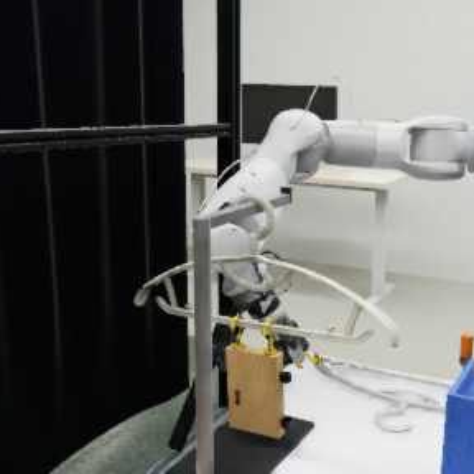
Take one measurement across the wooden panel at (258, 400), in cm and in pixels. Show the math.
Actual span ≈ 12.8 cm
Endpoints: (257, 347), (260, 434)
Span in the image = √((260 - 257)² + (434 - 347)²) = 87 px
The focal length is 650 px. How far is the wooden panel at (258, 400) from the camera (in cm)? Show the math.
Distance from the camera = focal length · actual span / span in the image = 650 · 12.8 / 87 = 95.6 cm
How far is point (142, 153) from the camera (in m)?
2.147
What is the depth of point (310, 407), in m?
1.073
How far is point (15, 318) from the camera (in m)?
1.769
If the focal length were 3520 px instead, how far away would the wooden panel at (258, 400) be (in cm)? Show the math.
Distance from the camera = focal length · actual span / span in the image = 3520 · 12.8 / 87 = 517.9 cm
